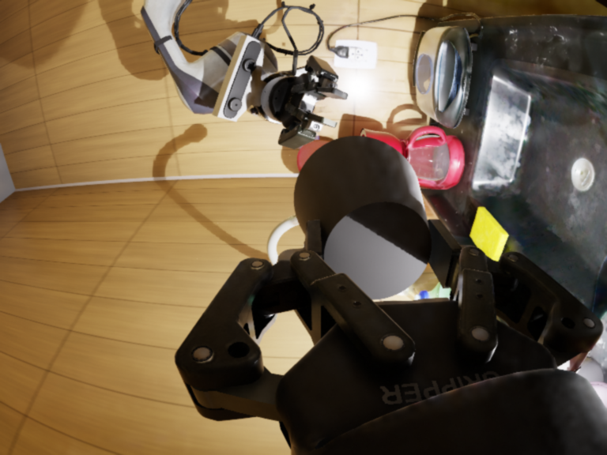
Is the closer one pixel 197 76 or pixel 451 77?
pixel 197 76

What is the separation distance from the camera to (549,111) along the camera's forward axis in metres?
0.453

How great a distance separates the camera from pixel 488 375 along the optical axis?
64 mm

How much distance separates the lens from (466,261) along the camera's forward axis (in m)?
0.111

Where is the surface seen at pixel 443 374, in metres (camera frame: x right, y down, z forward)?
(0.036, 0.038, 0.067)

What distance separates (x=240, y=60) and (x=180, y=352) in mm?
433

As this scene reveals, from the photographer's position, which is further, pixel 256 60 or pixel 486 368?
pixel 256 60

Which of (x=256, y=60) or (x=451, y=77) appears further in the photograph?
(x=451, y=77)

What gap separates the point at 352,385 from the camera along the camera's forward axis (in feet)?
0.222

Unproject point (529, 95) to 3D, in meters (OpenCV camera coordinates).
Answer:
(0.479, -0.279, 0.493)

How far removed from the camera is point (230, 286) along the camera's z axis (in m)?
0.104

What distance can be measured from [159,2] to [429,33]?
0.602 meters

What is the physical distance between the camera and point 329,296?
0.091m

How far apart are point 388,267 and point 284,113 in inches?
13.06

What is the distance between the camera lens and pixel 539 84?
1.369 feet

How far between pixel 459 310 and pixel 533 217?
1.963ft

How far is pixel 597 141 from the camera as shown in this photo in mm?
339
